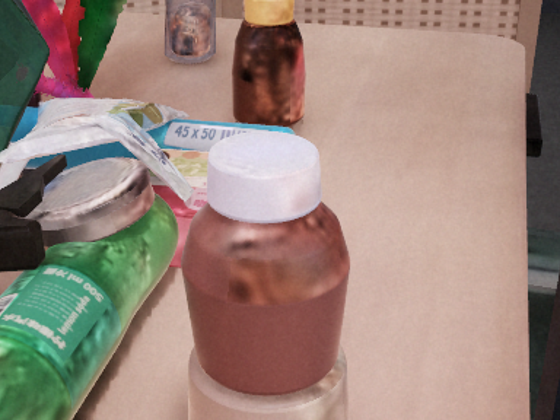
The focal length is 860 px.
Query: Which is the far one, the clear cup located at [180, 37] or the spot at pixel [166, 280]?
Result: clear cup located at [180, 37]
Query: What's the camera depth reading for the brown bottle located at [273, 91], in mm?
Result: 694
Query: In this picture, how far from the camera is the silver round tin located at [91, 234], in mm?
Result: 427
